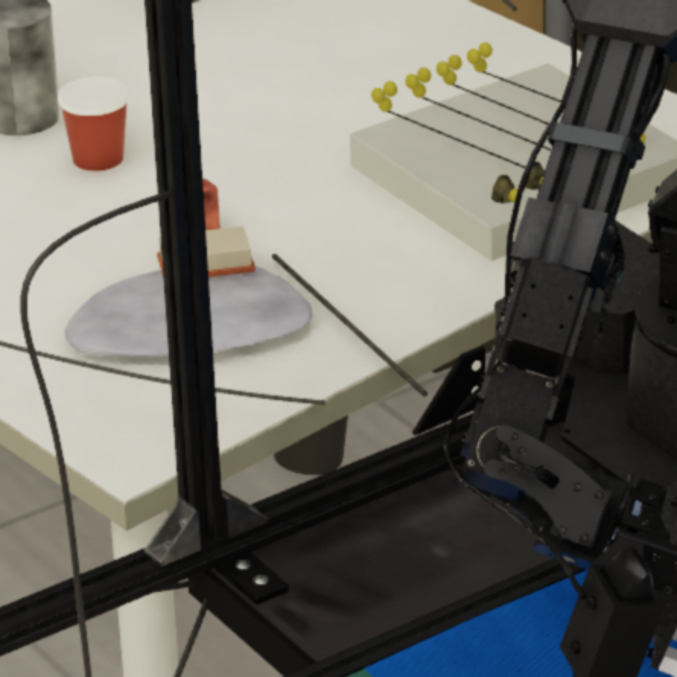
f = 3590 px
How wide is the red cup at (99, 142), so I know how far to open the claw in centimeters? The red cup at (99, 142) is roughly 5 cm across.
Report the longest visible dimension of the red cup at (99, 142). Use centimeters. A ruler laid along the red cup at (99, 142) would read about 7 cm.
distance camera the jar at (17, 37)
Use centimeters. The estimated depth of the jar at (17, 37) from the camera is 266 cm.
